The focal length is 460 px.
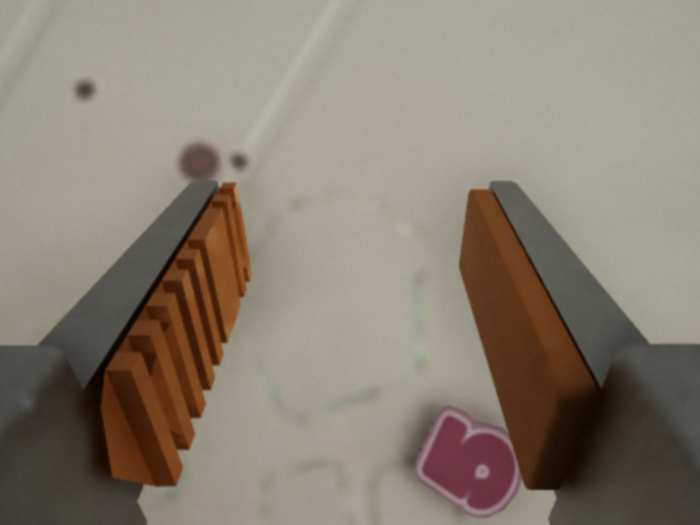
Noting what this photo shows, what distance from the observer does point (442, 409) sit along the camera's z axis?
0.345 ft

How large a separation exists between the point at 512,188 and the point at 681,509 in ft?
0.15

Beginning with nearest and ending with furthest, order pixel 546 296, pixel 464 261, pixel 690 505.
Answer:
1. pixel 690 505
2. pixel 546 296
3. pixel 464 261

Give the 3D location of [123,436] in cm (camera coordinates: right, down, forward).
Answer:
(-1.9, 1.5, 4.0)

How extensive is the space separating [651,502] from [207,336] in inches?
1.82

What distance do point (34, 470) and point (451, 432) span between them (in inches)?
3.53

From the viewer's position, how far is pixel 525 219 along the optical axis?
0.06 m

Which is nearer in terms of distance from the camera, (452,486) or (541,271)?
(541,271)

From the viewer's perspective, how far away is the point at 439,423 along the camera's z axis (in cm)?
10.5

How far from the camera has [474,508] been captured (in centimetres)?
10.5

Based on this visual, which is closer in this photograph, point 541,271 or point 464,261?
point 541,271

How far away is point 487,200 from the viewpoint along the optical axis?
0.06m

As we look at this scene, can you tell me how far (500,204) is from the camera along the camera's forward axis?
6.1cm

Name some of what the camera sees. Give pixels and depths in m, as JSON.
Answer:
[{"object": "maroon cutout", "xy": [464, 476], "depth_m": 0.105}]

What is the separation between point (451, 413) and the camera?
10.5 centimetres

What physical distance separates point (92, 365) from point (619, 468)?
0.04 m

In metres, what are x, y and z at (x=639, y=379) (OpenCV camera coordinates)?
(0.019, 0.008, 0.030)

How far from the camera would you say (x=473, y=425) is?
105 mm
